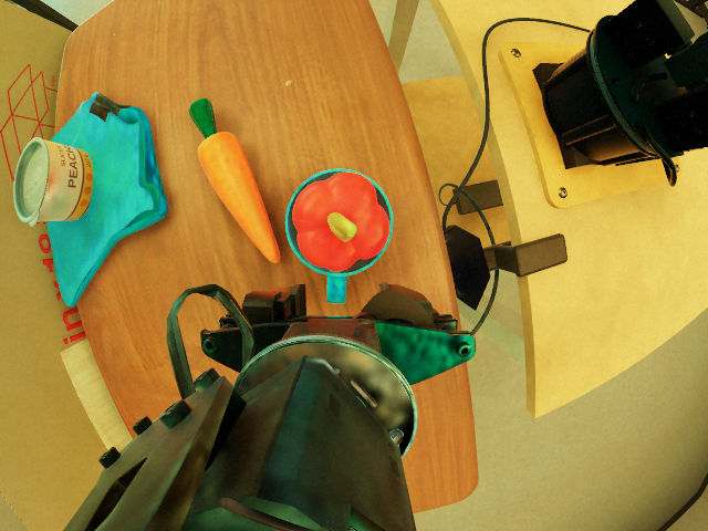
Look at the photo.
<question>Say the depth of the orange carrot at (218, 159). I need it in cm.</question>
<answer>16.5 cm</answer>
<question>Which is nearest the camera out of the blue folded cloth at (107, 127) and the red bell pepper at (334, 229)?</question>
<answer>the red bell pepper</answer>
<question>What's the distance to the can at (72, 167) from the camera position? I need it in cm.</question>
<answer>15.0 cm</answer>
<question>i need the depth for the spot at (576, 180)
I need it in cm.</question>
<answer>19.2 cm</answer>
<question>Distance from camera to the spot at (500, 278) minus distance to the spot at (687, 180): what is it? I need it in cm.</question>
<answer>71.2 cm</answer>
